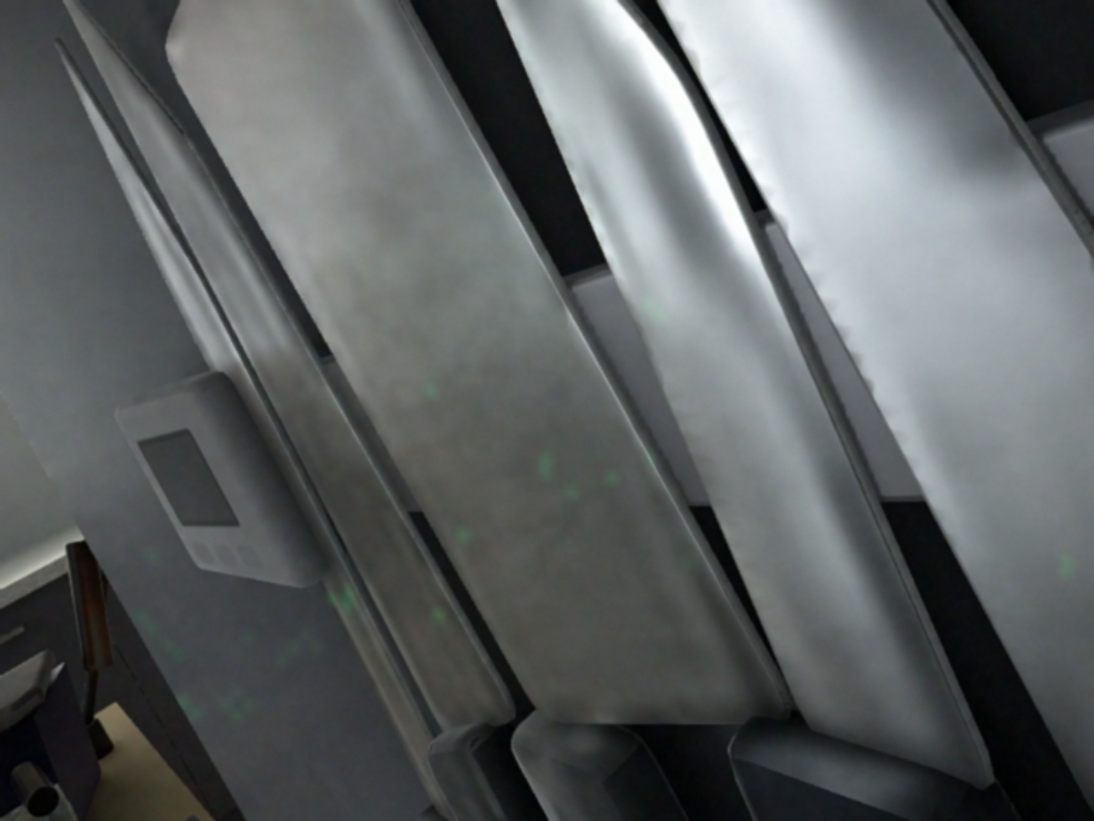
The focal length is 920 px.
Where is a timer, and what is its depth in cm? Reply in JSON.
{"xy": [193, 475], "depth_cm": 27.7}
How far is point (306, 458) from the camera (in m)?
0.24
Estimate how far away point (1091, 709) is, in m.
0.11
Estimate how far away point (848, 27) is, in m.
0.09
